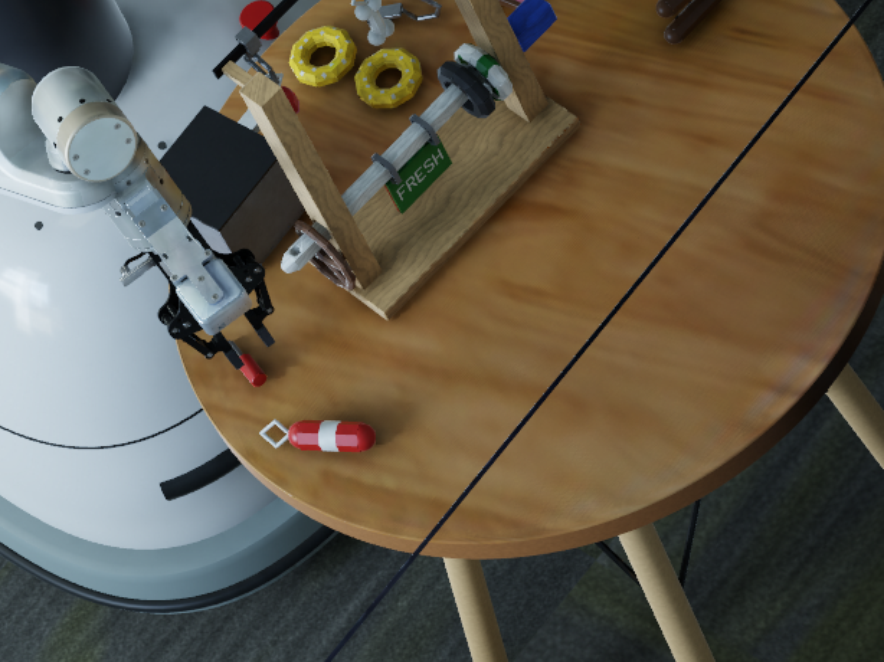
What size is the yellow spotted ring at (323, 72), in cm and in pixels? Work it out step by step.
Real size ≈ 5.6 cm
Opposite edges: (298, 80), (346, 32)
Size in the image = √((346 − 298)² + (80 − 32)²) = 68 px
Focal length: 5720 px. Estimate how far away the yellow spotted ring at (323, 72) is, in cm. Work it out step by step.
Depth = focal length × real size ÷ size in the image = 5720 × 5.6 ÷ 68 = 471.1 cm
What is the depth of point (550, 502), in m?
4.371
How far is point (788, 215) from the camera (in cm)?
444.2
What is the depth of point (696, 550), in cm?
521.5
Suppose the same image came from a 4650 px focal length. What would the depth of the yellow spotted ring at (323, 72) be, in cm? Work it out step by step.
Depth = focal length × real size ÷ size in the image = 4650 × 5.6 ÷ 68 = 382.9 cm
